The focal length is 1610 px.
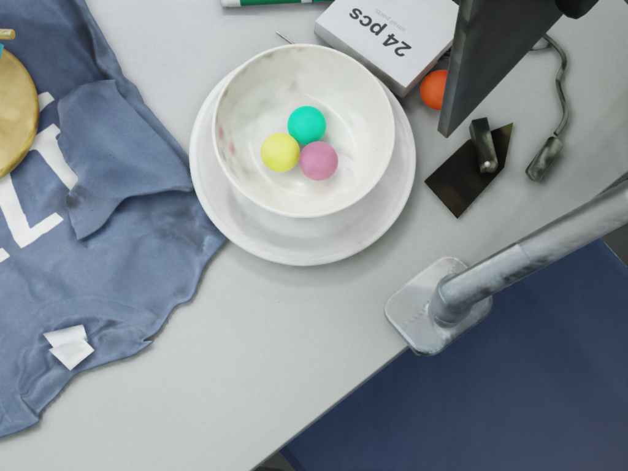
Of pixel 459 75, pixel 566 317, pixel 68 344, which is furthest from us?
pixel 566 317

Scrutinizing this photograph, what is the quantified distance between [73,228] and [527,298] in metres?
0.59

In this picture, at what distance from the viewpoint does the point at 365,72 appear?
1.59 meters

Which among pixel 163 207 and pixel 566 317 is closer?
pixel 163 207

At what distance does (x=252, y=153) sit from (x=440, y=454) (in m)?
0.46

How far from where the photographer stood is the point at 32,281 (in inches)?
62.43

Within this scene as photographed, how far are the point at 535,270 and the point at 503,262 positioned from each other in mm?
30

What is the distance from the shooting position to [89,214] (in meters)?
1.59

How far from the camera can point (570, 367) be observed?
188.6 centimetres

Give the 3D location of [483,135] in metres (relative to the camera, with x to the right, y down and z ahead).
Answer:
(0.171, -0.101, 1.624)

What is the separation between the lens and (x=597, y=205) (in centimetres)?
143.1

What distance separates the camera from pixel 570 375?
1.88m

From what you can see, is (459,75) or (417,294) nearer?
(459,75)

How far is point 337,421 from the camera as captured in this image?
73.05 inches

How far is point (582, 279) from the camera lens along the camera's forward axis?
1.92 meters

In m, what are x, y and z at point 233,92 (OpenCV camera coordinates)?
(-0.080, -0.141, 1.592)

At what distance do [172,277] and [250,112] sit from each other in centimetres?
18.5

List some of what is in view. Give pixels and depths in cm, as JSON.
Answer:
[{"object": "dark flat sheet", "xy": [449, 176], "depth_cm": 163.6}, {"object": "yellow ball", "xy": [276, 148], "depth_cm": 158.6}, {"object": "green ball", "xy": [313, 127], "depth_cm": 159.7}, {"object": "pink ball", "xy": [314, 154], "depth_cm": 158.7}]
